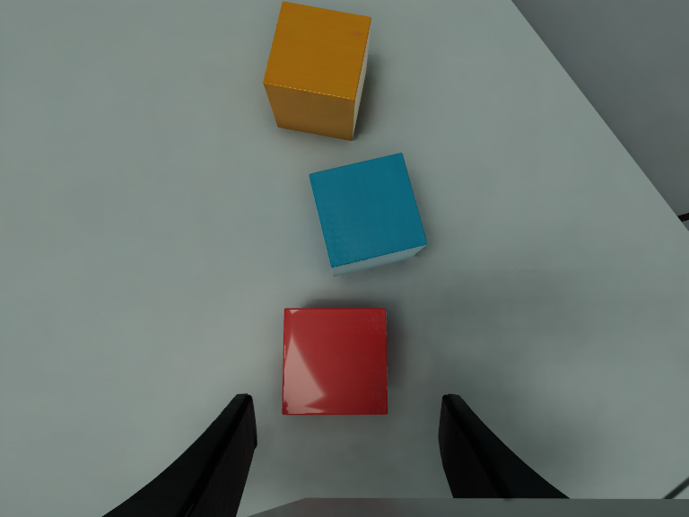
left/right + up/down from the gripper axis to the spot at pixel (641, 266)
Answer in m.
You'd move 0.146 m right and 0.030 m up.
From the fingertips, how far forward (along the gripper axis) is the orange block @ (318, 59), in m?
Approximately 0.071 m.
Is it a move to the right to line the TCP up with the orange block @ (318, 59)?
No
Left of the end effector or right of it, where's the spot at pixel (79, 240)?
I'm going with left.
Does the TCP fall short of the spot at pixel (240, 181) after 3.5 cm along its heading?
Yes
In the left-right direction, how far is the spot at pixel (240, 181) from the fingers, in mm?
54 mm left, approximately.
